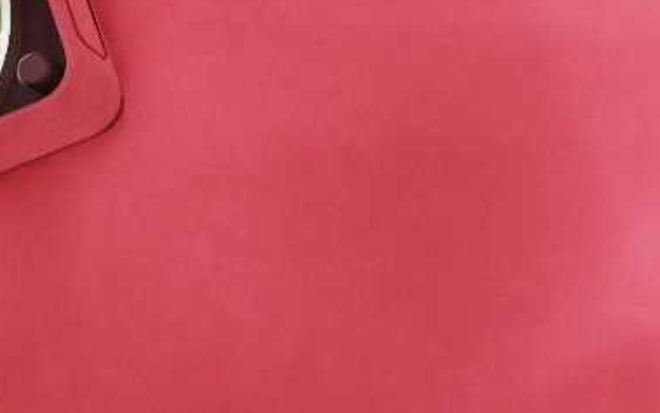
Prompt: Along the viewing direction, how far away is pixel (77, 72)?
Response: 4.3 inches

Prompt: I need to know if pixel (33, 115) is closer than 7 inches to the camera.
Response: yes

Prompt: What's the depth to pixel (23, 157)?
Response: 4.8 inches

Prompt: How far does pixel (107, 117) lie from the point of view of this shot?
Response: 4.8 inches

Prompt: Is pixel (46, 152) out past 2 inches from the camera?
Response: yes

